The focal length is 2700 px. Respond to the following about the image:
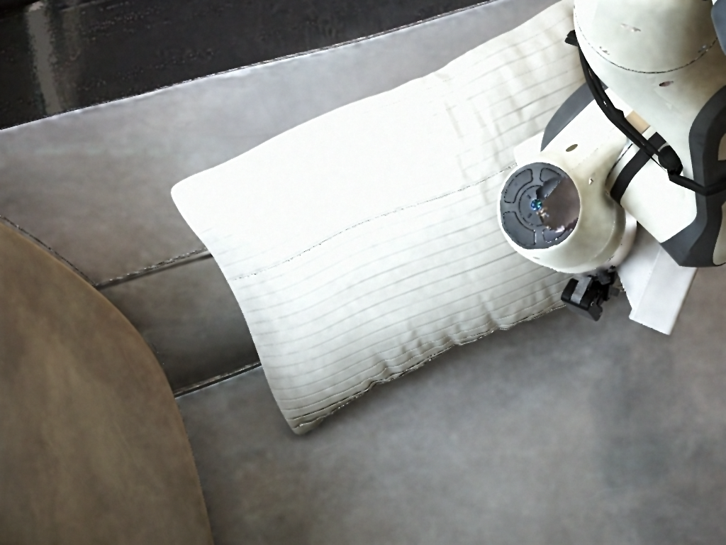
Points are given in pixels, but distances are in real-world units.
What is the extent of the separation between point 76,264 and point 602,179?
615 millimetres

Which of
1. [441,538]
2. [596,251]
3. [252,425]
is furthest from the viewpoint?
[252,425]

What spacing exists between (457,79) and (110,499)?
0.495m

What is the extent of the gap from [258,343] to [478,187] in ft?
0.834

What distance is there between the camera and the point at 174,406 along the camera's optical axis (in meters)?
2.509

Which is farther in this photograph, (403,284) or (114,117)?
(114,117)

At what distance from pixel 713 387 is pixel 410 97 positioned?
1.241 ft

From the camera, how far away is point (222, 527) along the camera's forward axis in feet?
8.183

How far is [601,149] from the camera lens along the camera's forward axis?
2.153 meters

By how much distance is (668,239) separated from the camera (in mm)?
2160

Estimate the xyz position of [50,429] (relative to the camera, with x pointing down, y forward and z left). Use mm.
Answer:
(130, 2232, 258)

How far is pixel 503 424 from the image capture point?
2.458 m

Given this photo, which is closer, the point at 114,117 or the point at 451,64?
the point at 451,64

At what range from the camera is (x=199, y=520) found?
2.407 m

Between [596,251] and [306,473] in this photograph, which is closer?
[596,251]

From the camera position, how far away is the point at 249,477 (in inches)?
99.30

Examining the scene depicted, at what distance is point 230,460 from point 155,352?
145 millimetres

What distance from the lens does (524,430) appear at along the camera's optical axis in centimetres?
244.8

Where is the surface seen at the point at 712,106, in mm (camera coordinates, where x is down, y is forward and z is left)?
(-122, 1987, -258)

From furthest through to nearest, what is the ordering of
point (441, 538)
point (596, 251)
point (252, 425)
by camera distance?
point (252, 425) → point (441, 538) → point (596, 251)

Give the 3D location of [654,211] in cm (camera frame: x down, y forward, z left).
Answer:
(-4.9, 215.8, -23.3)

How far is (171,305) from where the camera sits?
2.579 metres

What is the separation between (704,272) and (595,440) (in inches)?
8.46
